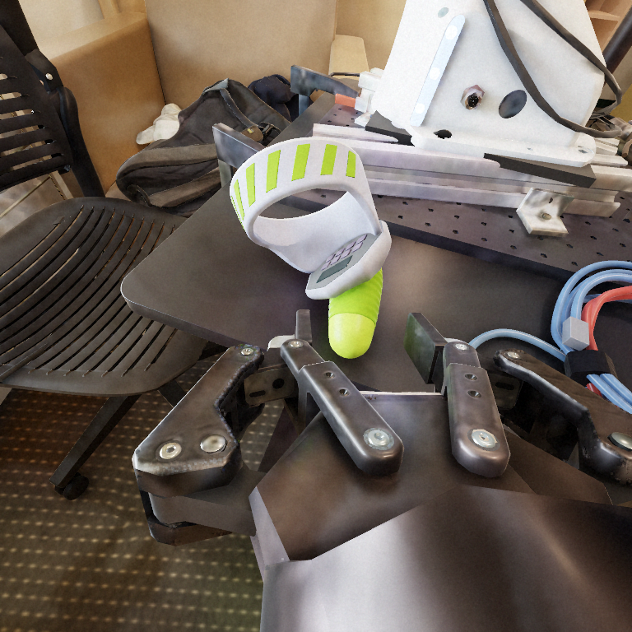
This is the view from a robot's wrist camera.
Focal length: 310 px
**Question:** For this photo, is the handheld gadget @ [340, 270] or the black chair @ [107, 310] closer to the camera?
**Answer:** Should be the handheld gadget.

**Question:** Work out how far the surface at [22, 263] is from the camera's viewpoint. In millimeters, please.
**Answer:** The depth is 597 millimetres.

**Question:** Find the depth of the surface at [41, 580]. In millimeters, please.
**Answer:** Maybe 633 millimetres.

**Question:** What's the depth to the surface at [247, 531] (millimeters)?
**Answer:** Looks like 71 millimetres.

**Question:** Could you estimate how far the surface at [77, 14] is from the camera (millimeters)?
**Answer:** That's 970 millimetres.

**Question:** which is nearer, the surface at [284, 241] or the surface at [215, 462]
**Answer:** Going with the surface at [215, 462].

